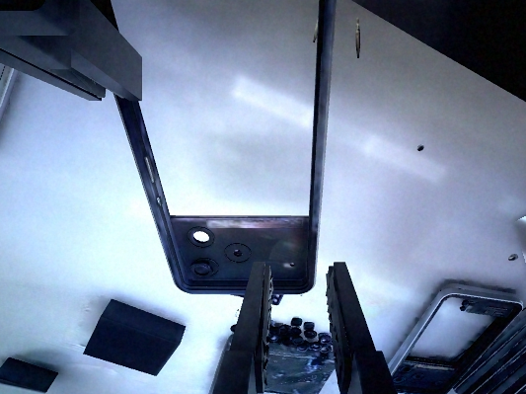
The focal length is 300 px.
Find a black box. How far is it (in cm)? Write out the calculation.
Position in the image: (127, 335)
Edge pixels: (96, 325), (172, 354)
Size in the image = sqrt((172 - 96)^2 + (354 - 325)^2) = 81 px
Real size: about 7.8 cm
Depth = focal length * real size / size in the image = 300 * 7.8 / 81 = 28.9 cm
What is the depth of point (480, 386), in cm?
33.6
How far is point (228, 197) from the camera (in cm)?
23.5
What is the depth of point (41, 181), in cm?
22.8
